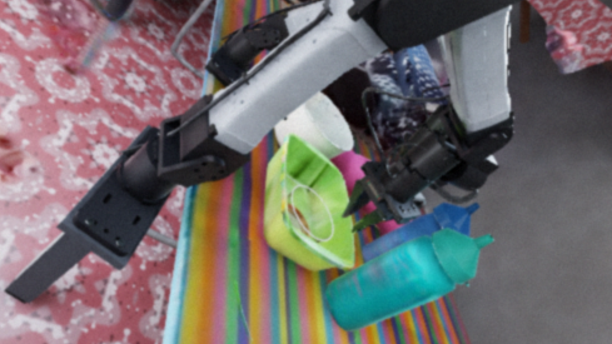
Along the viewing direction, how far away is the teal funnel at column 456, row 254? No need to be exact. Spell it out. Sixty centimetres.
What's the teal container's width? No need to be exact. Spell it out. Nine centimetres.
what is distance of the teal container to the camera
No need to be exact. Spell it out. Sixty-two centimetres.
